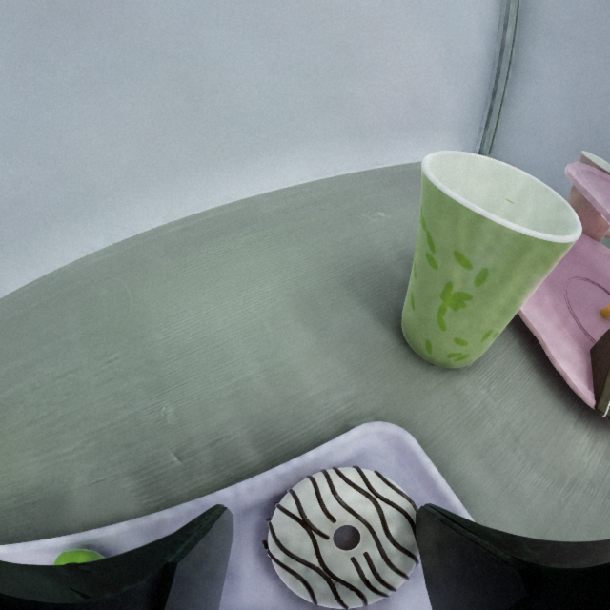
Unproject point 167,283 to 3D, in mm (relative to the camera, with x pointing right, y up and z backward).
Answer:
(-112, 17, -237)

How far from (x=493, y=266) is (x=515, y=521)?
0.138 m

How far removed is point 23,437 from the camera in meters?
0.138

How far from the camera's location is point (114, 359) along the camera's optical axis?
18.6cm

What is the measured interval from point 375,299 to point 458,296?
0.297ft

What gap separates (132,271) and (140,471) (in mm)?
176

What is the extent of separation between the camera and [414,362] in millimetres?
187

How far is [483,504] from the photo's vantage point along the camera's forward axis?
12.3cm

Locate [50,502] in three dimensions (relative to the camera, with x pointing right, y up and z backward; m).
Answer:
(-0.150, -0.117, -0.114)

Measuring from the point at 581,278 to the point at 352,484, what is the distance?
322 mm

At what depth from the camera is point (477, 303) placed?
132 mm

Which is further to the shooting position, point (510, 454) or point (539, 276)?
point (510, 454)

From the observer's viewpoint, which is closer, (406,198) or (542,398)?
(542,398)

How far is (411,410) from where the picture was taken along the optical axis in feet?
0.542

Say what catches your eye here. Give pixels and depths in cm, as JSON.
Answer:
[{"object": "green mug", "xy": [463, 281], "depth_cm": 12.9}]

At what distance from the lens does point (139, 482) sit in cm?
13.3

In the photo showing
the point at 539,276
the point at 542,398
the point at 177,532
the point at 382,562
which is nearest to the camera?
the point at 177,532

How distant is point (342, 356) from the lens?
0.191 m
